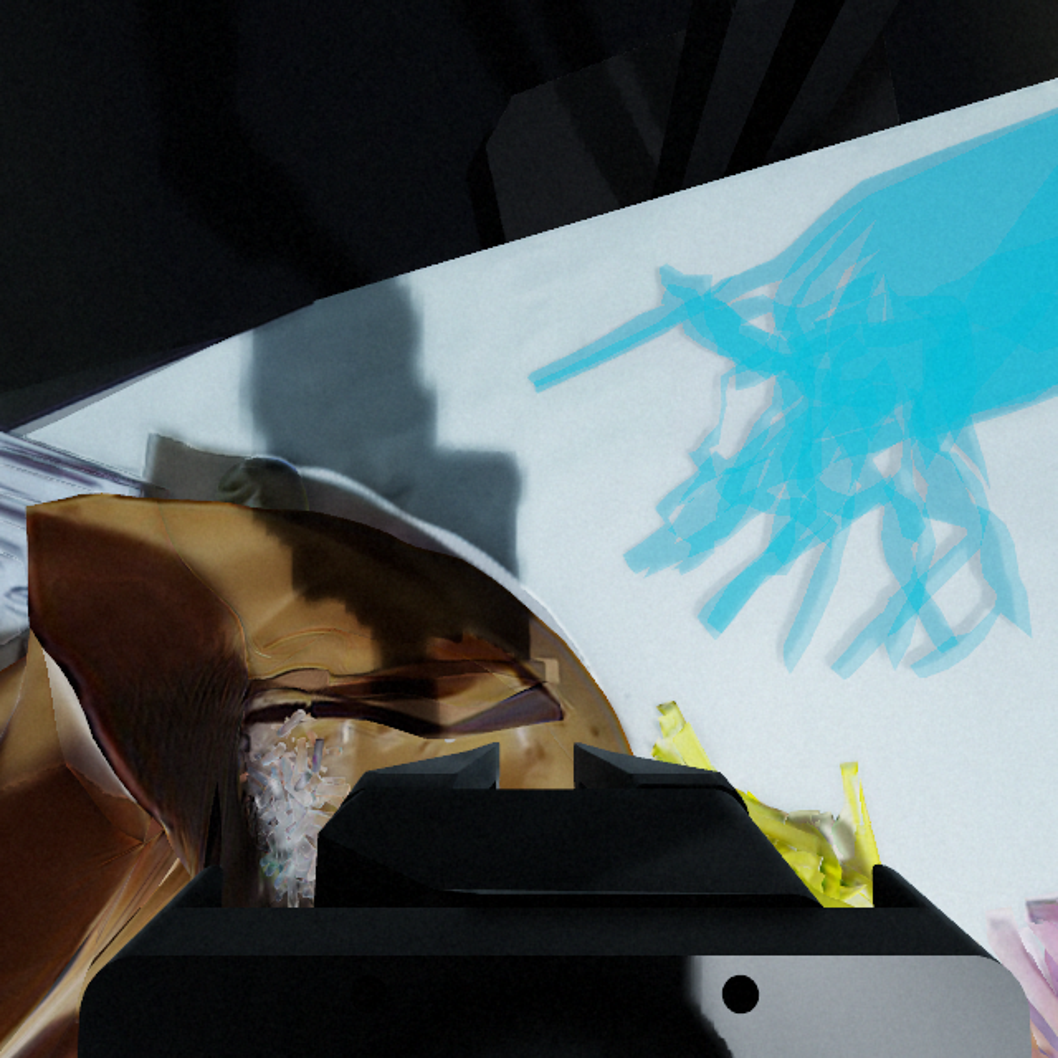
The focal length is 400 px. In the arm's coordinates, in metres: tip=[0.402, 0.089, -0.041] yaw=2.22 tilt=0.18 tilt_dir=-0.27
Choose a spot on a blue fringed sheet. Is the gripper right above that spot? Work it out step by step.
Blue fringed sheet: at (961, 349)
Spot straight below the gripper: (546, 711)
Error right in the picture ≈ 0.177 m
Error up in the picture ≈ 0.159 m
Picture right, in the arm's axes = (cos(yaw), sin(yaw)) = (cos(2.22), sin(2.22)) = (-0.605, 0.797)
Picture up, in the arm's axes = (-sin(yaw), cos(yaw)) = (-0.797, -0.605)
Move = error right × picture right + error up × picture up = 0.177 × (-0.605, 0.797) + 0.159 × (-0.797, -0.605) = (-0.234, 0.045) m
New position = tip + move = (0.402, 0.089) + (-0.234, 0.045) = (0.168, 0.134) m
Distance to move = √((-0.234)² + 0.045²) = 0.238 m
Lined up (within 0.02 m)? 0.238 ≥ 0.02, so no
